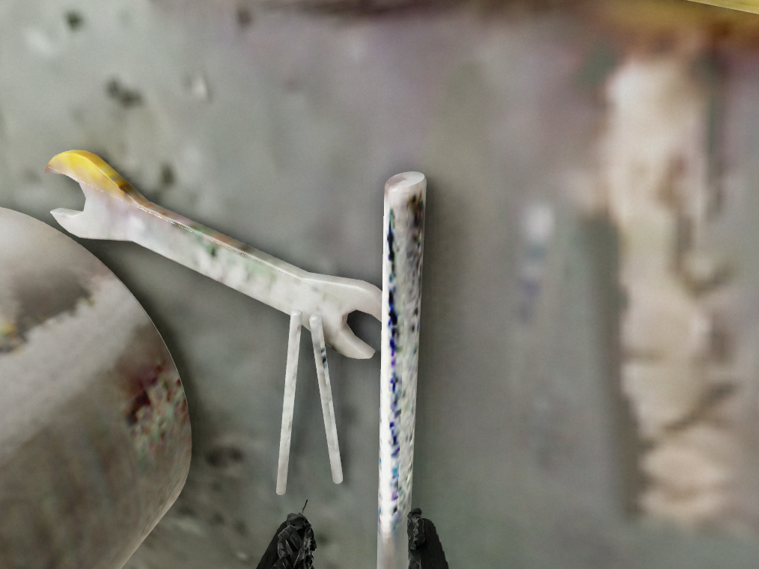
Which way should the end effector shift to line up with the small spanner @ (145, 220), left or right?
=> left
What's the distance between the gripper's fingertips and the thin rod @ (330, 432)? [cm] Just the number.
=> 2.3
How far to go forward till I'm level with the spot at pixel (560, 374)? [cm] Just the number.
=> 1.5
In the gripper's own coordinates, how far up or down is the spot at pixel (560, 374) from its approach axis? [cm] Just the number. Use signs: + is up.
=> 2.8
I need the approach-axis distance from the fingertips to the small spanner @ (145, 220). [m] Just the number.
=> 0.044
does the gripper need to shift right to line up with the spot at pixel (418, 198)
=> yes
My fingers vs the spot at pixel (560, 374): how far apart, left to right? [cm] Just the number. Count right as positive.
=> 4.0
